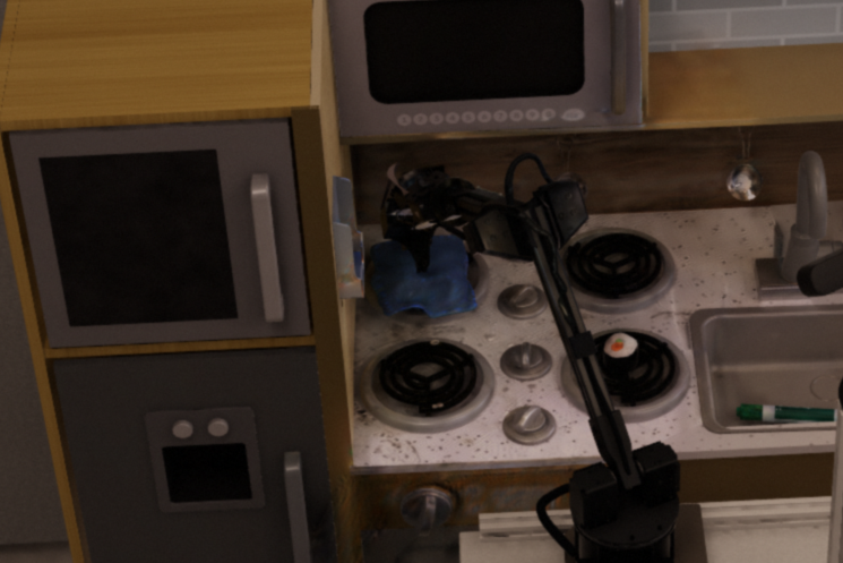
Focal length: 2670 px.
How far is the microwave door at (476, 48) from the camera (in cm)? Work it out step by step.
True size ≈ 30.3 cm
Opposite edges: (333, 55), (640, 42)
Apparent size = √((640 − 333)² + (55 − 42)²) = 307 px
Depth = focal length × true size ÷ apparent size = 2670 × 30.3 ÷ 307 = 263.5 cm
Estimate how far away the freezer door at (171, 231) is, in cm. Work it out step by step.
True size ≈ 25.2 cm
Opposite edges: (28, 239), (299, 225)
Apparent size = √((299 − 28)² + (239 − 225)²) = 271 px
Depth = focal length × true size ÷ apparent size = 2670 × 25.2 ÷ 271 = 248.3 cm
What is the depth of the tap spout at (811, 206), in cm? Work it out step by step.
True size ≈ 8.9 cm
Opposite edges: (811, 150), (811, 237)
Apparent size = 237 − 150 = 87 px
Depth = focal length × true size ÷ apparent size = 2670 × 8.9 ÷ 87 = 273.1 cm
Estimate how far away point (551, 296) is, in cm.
240.3
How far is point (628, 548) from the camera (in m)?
2.399
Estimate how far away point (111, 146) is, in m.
2.414
